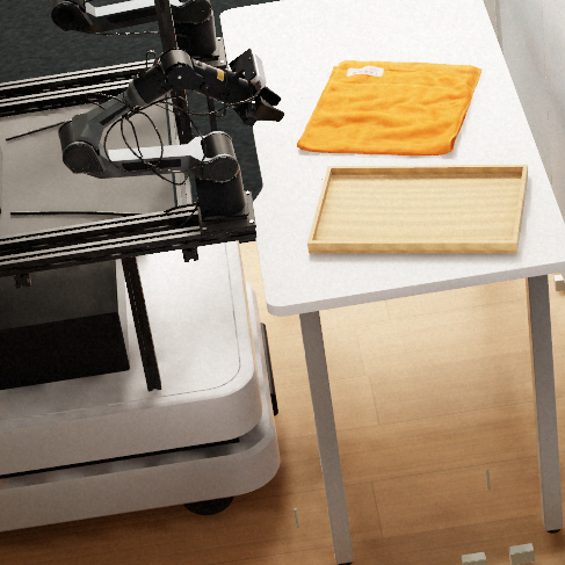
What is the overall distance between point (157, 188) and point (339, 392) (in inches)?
33.46

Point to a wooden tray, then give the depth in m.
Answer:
(406,244), 4.239 m

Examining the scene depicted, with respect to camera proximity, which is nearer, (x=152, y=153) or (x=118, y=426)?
(x=152, y=153)

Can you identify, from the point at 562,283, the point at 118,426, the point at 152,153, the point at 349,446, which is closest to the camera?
the point at 152,153

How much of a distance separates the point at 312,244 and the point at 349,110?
501mm

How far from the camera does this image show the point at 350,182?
4.460 meters

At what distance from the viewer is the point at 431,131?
4.569 meters

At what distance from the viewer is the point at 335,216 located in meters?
4.370

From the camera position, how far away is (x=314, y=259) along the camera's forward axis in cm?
427.5

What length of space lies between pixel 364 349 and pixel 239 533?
673 millimetres

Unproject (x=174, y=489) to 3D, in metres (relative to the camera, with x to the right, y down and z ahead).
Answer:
(-0.234, 0.449, 4.727)

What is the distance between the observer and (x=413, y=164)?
177.20 inches

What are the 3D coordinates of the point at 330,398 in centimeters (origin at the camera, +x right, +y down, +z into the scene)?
(9.5, 23.3, 437.3)

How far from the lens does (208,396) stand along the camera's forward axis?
15.130 feet

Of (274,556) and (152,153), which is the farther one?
(274,556)

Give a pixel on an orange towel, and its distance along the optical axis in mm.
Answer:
(355, 91), 4737 mm

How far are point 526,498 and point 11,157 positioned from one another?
1.341 m

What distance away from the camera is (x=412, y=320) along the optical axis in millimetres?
5307

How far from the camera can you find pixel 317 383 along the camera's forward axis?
4348mm
